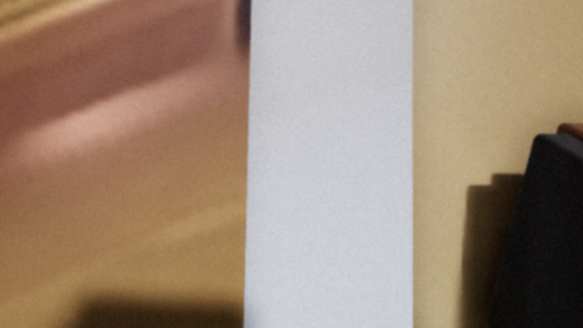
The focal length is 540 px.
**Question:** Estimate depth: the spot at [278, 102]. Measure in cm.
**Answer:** It's about 7.5 cm away.

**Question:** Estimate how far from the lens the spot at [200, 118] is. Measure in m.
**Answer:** Its depth is about 0.072 m.

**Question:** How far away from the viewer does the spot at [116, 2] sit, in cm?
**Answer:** About 7.2 cm.

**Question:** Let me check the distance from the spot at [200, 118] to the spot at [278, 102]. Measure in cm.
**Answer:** Roughly 1.1 cm in a straight line.

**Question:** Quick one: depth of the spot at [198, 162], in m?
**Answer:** Approximately 0.071 m.

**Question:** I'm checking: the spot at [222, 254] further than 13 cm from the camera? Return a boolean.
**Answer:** false

